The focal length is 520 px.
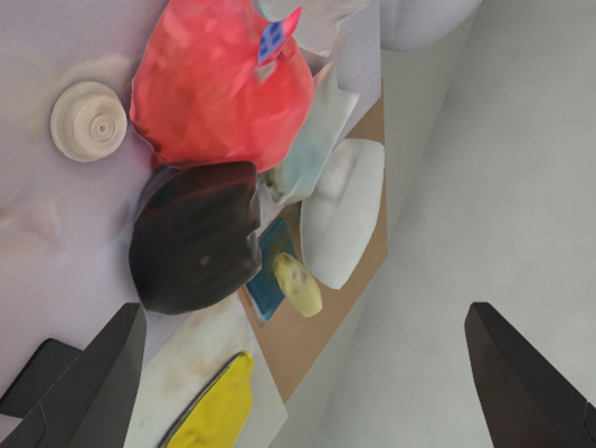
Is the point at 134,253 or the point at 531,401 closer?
the point at 531,401

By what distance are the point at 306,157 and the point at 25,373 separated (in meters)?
0.455

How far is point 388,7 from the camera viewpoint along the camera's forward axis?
1159mm

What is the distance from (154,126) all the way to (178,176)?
0.072 metres

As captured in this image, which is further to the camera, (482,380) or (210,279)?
(210,279)

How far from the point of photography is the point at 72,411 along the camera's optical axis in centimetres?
10.2

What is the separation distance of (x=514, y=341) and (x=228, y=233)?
498 mm

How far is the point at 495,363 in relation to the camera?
0.122 meters

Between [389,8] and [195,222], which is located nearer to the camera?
[195,222]

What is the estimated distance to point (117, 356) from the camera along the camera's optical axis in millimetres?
116

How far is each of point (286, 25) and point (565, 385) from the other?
1.514 feet

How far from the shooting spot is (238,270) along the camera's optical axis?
664 mm

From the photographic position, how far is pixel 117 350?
0.383ft

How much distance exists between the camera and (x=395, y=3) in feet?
3.781

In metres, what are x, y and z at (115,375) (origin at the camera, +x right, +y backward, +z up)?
(-0.041, -0.115, -0.034)

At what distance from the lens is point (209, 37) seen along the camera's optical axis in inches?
19.10

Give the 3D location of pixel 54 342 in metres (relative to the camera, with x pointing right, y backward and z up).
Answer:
(-0.245, -0.515, -0.119)

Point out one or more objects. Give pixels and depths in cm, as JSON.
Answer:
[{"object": "yellow cloth", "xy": [214, 417], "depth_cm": 86.2}, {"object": "black pouch", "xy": [202, 203], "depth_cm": 53.9}, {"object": "red plastic bag", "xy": [208, 90], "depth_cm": 50.5}]
